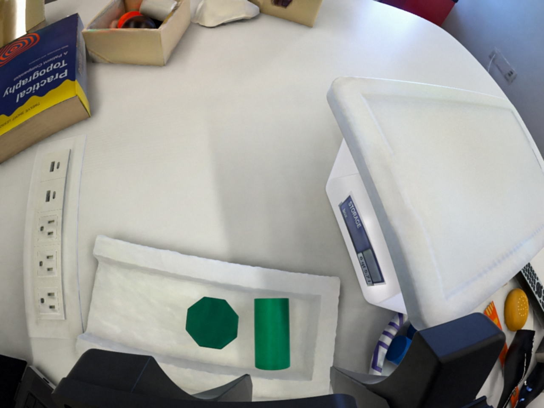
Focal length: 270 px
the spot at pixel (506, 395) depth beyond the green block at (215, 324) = 3 cm
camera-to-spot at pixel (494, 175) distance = 20 cm
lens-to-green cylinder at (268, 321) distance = 20 cm
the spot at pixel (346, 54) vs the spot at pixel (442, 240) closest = the spot at pixel (442, 240)
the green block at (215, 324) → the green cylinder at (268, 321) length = 4 cm
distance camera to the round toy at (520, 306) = 27 cm
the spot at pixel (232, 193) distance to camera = 27 cm
